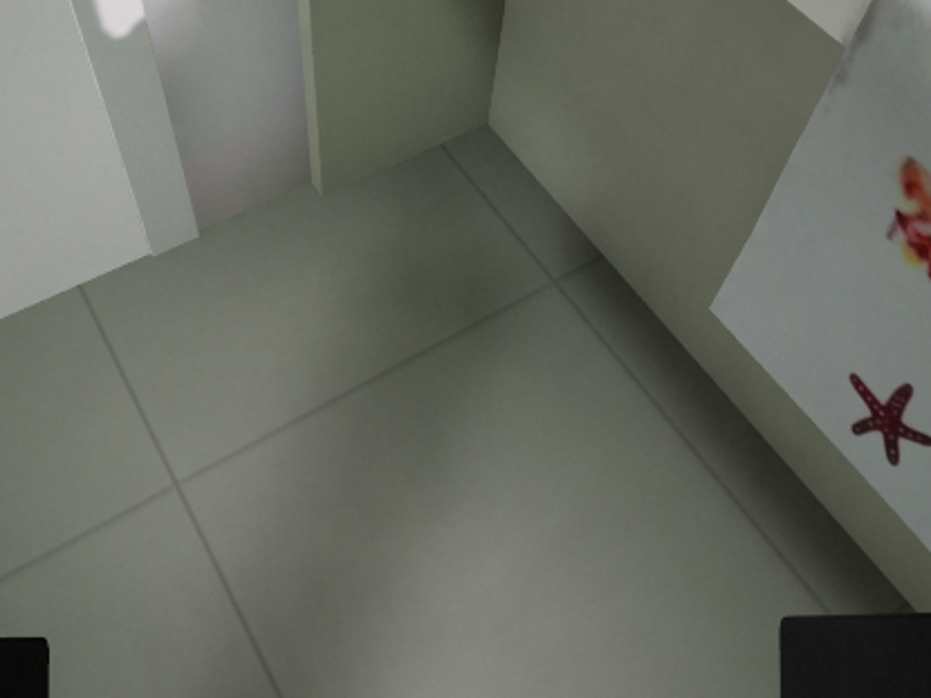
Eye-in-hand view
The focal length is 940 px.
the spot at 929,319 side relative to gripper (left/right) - right
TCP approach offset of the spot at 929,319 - 220 mm
